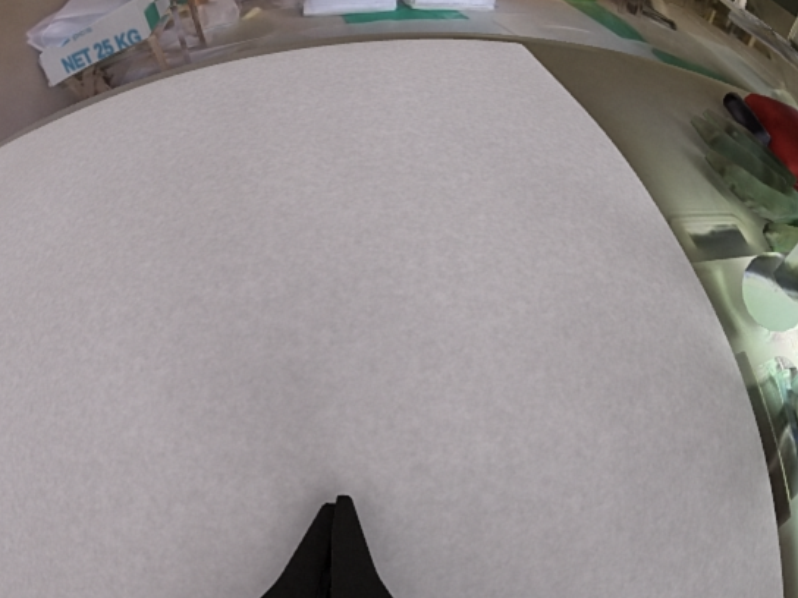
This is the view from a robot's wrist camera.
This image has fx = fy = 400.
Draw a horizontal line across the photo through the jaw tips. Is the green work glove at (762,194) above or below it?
above
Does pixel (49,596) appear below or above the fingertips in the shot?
below
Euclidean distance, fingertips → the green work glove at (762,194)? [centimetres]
29.0 centimeters
